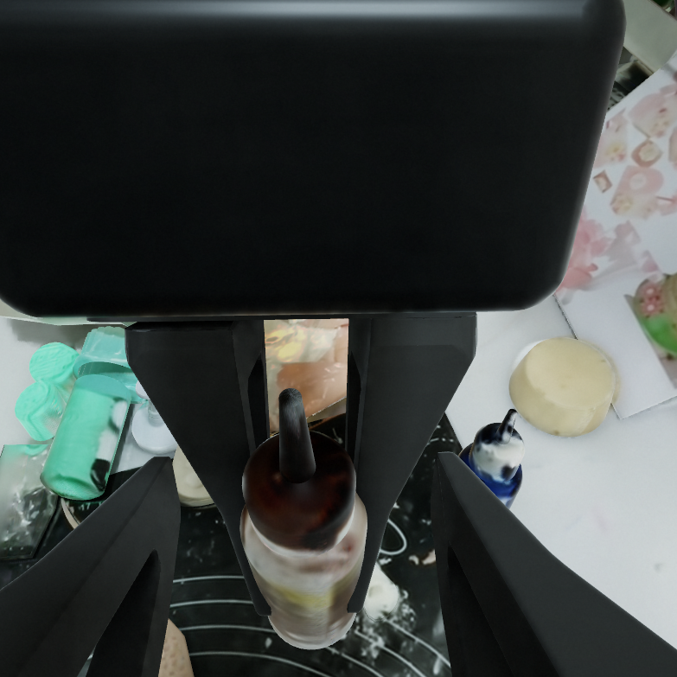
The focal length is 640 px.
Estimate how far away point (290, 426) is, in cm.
9.4
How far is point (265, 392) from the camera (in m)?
0.169
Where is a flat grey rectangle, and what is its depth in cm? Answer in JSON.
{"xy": [27, 507], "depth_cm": 37.1}
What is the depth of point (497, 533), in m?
0.079
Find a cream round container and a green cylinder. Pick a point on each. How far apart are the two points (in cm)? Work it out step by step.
Cream round container: at (576, 399), depth: about 39.0 cm
Green cylinder: at (101, 430), depth: about 37.1 cm
Gap across the image: about 28.4 cm
Depth gap = 39.0 - 37.1 = 1.9 cm
Total distance = sqrt(gap across the image^2 + depth gap^2) = sqrt(28.4^2 + 1.9^2) = 28.5 cm
